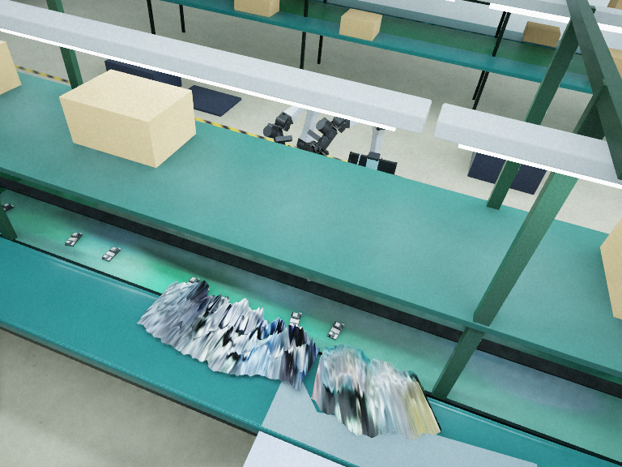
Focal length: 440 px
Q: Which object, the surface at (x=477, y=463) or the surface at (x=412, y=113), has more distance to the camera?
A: surface at (x=477, y=463)
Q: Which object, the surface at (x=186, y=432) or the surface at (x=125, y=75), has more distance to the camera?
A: surface at (x=186, y=432)
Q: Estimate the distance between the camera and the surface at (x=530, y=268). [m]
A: 1.53
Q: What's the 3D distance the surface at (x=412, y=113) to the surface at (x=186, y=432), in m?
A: 2.01
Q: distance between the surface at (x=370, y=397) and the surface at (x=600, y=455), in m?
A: 0.81
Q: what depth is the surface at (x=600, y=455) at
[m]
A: 1.54
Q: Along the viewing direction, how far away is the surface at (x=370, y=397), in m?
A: 1.59
